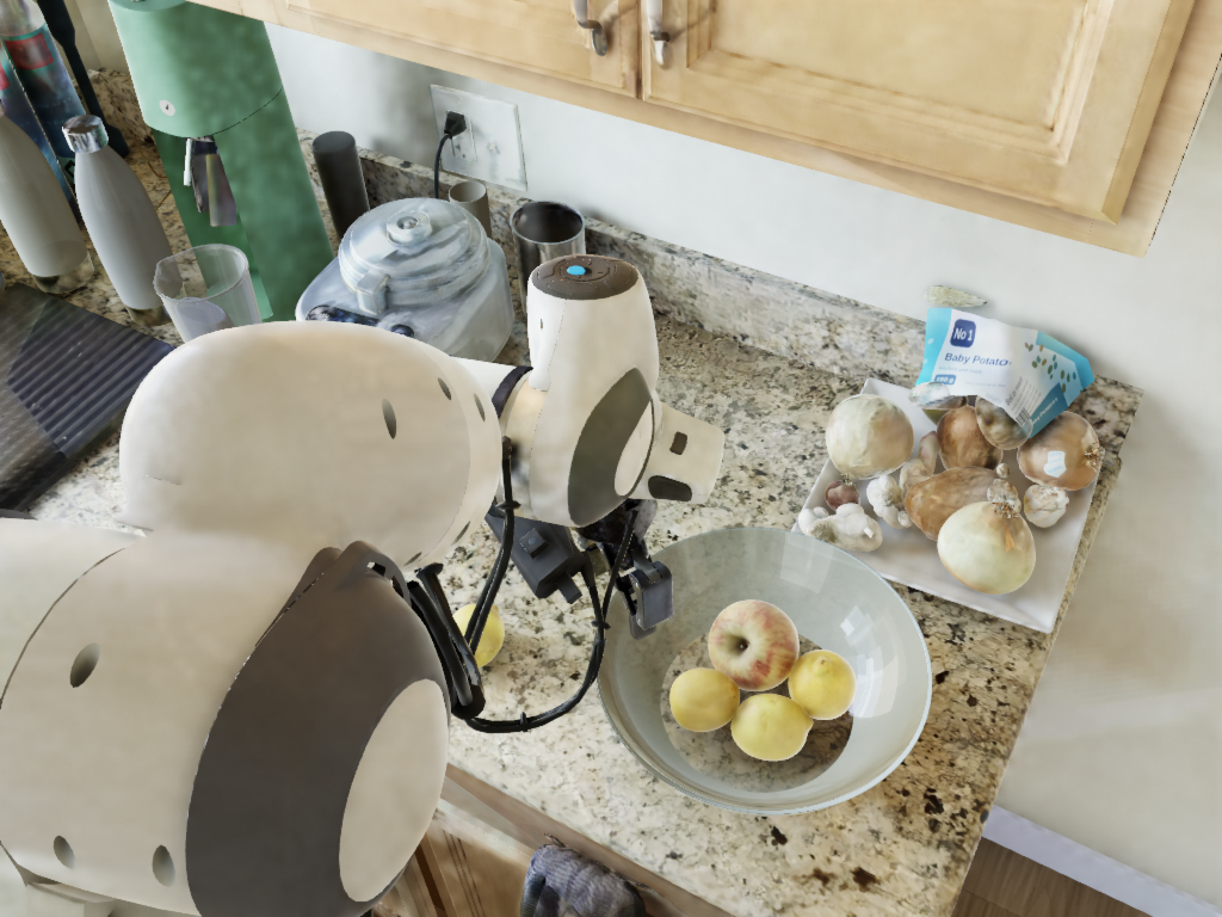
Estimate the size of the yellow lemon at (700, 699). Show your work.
Real size ≈ 6.3 cm
Edges: (669, 699), (739, 699)
Size in the image = 739 − 669 = 70 px
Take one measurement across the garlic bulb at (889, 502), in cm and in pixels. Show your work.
Real size ≈ 5.8 cm
Edges: (877, 478), (902, 528)
Size in the image = √((902 − 877)² + (528 − 478)²) = 56 px
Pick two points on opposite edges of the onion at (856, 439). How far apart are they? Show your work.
Real size ≈ 9.1 cm
Edges: (827, 449), (910, 421)
Size in the image = √((910 − 827)² + (449 − 421)²) = 88 px
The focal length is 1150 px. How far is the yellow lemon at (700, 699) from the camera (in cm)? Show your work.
Depth = focal length × real size ÷ size in the image = 1150 × 6.3 ÷ 70 = 103.5 cm
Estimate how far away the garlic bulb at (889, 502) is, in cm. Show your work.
Depth = focal length × real size ÷ size in the image = 1150 × 5.8 ÷ 56 = 119.1 cm
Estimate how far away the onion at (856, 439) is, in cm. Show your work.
Depth = focal length × real size ÷ size in the image = 1150 × 9.1 ÷ 88 = 118.9 cm
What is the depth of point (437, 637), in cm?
43.1
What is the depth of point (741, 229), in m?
1.34
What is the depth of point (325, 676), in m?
0.32
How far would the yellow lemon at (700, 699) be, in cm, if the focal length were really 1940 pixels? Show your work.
Depth = focal length × real size ÷ size in the image = 1940 × 6.3 ÷ 70 = 174.6 cm
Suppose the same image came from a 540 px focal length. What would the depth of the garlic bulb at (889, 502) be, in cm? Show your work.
Depth = focal length × real size ÷ size in the image = 540 × 5.8 ÷ 56 = 55.9 cm
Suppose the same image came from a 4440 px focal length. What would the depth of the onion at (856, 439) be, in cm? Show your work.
Depth = focal length × real size ÷ size in the image = 4440 × 9.1 ÷ 88 = 459.1 cm
